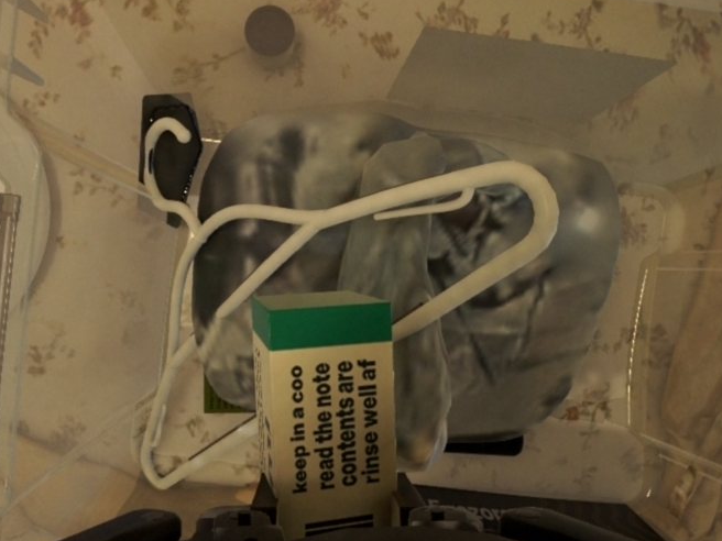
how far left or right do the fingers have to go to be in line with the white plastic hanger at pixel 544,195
84 mm right
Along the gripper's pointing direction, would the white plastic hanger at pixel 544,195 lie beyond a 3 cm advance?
yes
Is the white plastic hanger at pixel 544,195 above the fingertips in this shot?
yes
